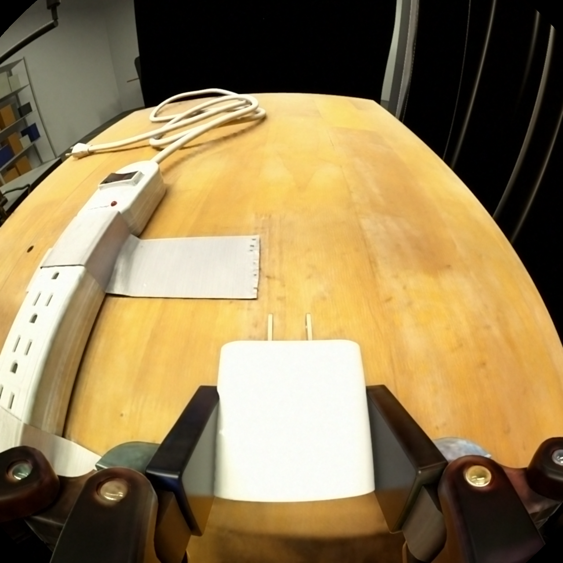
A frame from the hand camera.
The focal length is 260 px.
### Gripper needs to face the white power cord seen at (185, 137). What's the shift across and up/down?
104 mm left, then 178 mm up

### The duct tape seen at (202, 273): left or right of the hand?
Left

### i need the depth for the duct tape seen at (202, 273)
138 mm

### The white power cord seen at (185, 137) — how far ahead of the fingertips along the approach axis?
174 mm

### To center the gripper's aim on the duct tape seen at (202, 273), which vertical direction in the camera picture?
Up

